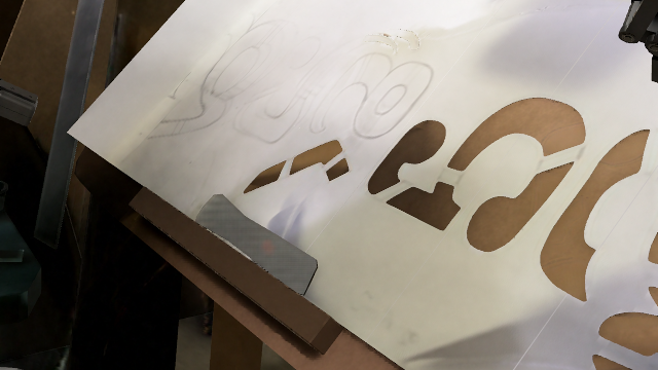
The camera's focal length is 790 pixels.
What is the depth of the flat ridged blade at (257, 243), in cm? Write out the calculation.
Real span ~ 2.6 cm
Edge pixels: (249, 256), (268, 229)
Span in pixels = sqrt((268 - 249)**2 + (256 - 229)**2) = 33 px
Distance = focal length * real span / span in pixels = 790 * 2.6 / 33 = 62.2 cm
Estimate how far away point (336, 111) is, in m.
0.679
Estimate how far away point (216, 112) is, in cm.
78.7
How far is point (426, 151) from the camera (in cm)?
59.2
